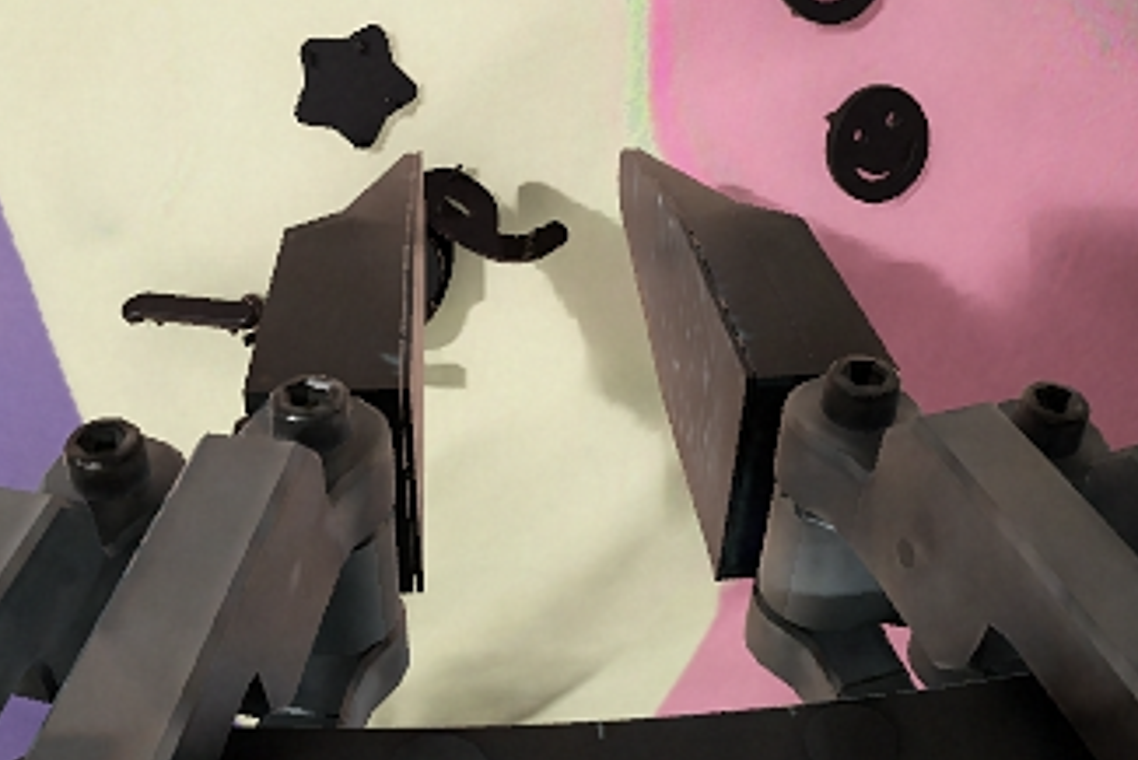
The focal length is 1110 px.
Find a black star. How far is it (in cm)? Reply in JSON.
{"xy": [362, 106], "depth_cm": 15.0}
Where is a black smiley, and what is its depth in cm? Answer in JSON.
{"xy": [898, 148], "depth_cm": 16.4}
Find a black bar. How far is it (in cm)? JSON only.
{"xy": [208, 309], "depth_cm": 15.0}
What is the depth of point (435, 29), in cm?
15.0
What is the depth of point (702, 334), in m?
0.092
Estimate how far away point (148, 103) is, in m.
0.150
